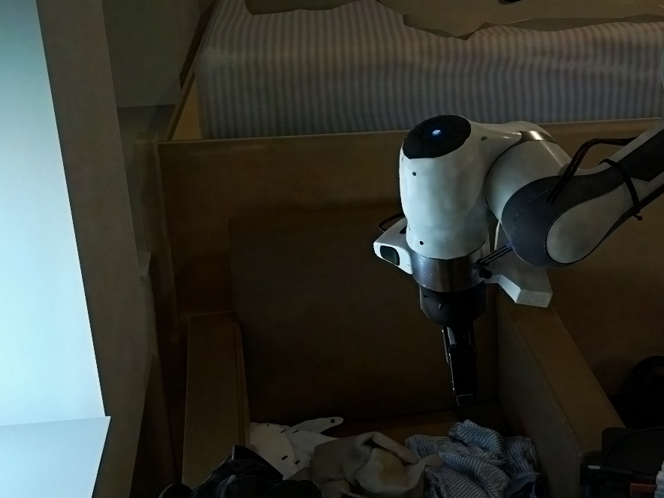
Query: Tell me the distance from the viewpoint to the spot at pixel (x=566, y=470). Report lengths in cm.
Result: 188
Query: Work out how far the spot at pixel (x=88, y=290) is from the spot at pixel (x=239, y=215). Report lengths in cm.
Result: 72
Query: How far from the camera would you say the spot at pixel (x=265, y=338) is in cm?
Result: 226
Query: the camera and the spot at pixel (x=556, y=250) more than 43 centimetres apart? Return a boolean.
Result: true
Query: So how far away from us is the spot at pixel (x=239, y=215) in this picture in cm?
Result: 242
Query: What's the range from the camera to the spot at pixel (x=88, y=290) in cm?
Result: 174
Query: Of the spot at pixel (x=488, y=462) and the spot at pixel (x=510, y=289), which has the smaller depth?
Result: spot at pixel (x=510, y=289)
